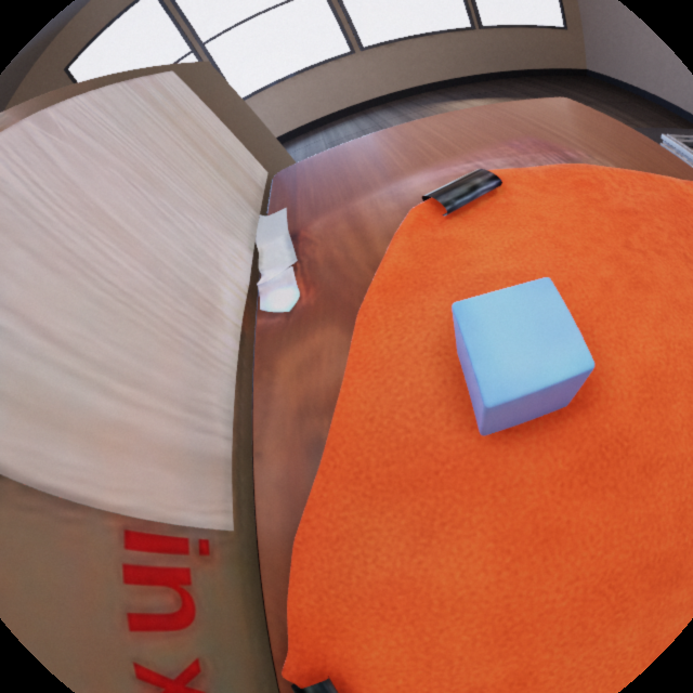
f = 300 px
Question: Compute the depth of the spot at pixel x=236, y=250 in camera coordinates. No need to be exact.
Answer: 6 in.

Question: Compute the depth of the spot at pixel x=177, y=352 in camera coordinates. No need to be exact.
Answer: 4 in.

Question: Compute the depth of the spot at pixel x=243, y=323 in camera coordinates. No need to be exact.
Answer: 6 in.

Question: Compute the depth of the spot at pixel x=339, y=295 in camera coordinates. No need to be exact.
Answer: 5 in.

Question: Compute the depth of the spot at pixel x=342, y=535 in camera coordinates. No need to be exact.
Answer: 3 in.

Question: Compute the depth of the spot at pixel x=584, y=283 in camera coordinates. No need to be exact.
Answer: 4 in.

